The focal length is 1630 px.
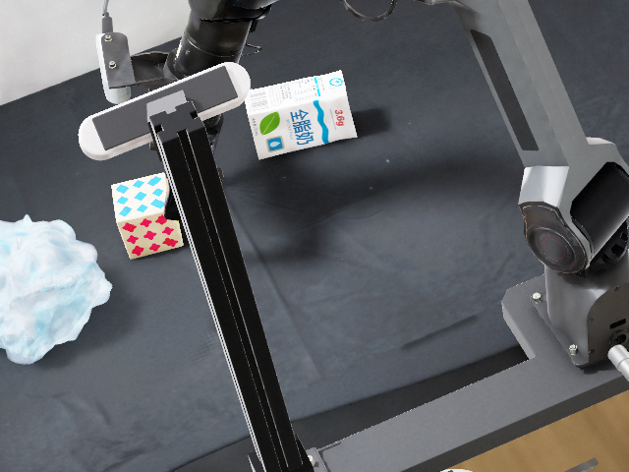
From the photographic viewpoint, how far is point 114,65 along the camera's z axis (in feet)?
5.006

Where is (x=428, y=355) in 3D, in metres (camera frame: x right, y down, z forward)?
(0.106, 0.110, 1.508)

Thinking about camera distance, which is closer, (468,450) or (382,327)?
(468,450)

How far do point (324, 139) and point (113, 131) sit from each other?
0.641m

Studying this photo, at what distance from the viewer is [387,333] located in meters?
1.534

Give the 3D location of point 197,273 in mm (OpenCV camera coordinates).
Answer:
(-117, 38, 1628)

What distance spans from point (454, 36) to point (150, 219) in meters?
0.425

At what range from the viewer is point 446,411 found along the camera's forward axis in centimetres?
141.1

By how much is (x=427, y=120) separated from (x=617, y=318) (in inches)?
16.36

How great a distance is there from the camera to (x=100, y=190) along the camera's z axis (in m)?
1.737

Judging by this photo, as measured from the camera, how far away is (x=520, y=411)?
140.0cm

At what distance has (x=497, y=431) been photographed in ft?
4.564

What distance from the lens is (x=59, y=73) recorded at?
1871mm

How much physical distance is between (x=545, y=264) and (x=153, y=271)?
449mm

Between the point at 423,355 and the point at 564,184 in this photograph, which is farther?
the point at 423,355

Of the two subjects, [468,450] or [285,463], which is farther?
[468,450]

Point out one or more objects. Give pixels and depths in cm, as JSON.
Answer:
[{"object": "puzzle cube", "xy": [137, 204], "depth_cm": 163.0}, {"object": "white milk carton", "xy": [293, 104], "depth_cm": 168.3}]

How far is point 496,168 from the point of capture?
65.39 inches
